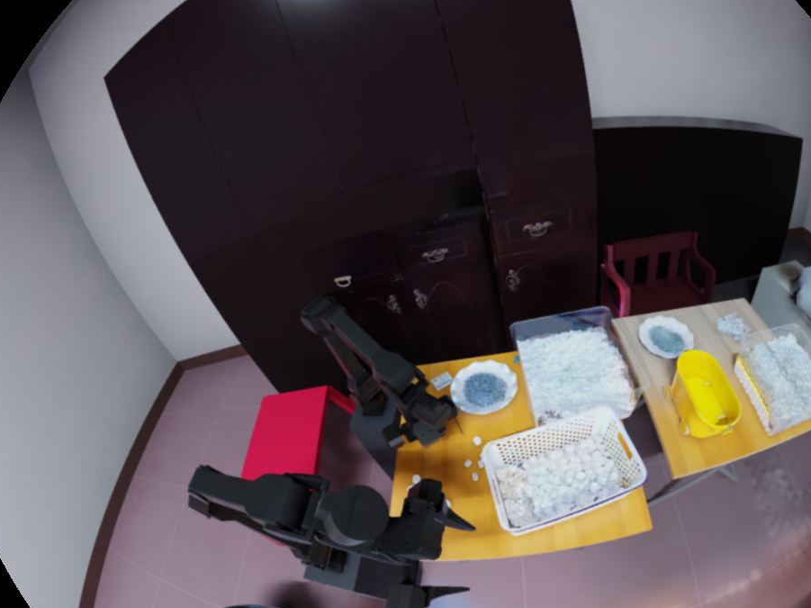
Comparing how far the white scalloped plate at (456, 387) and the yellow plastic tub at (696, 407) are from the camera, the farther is the white scalloped plate.
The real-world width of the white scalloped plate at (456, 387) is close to 8 inches.
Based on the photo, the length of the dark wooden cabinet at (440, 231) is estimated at 13 inches.
